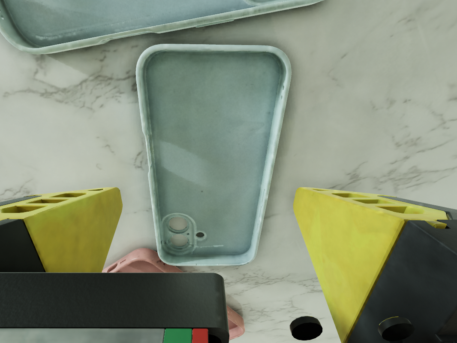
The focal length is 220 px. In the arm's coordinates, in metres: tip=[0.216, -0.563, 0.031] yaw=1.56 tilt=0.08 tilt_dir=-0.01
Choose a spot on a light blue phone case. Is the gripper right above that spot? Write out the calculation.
Light blue phone case: at (226, 150)
Spot straight below the gripper: (206, 173)
Offset right in the picture ≈ 0.012 m
Offset up in the picture ≈ 0.016 m
Picture right, in the arm's axes = (cos(yaw), sin(yaw)) = (cos(1.56), sin(1.56)) = (0.011, 1.000)
Picture up, in the arm's axes = (-sin(yaw), cos(yaw)) = (-1.000, 0.011)
Move = offset right × picture right + offset up × picture up = 0.012 × (0.011, 1.000) + 0.016 × (-1.000, 0.011) = (-0.016, 0.012) m
Goal = tip + move = (0.216, -0.563) + (-0.016, 0.012) = (0.200, -0.551) m
Distance to move = √((-0.016)² + 0.012²) = 0.02000 m
Lined up (within 0.02 m)? 0.02000 ≥ 0.02, so no
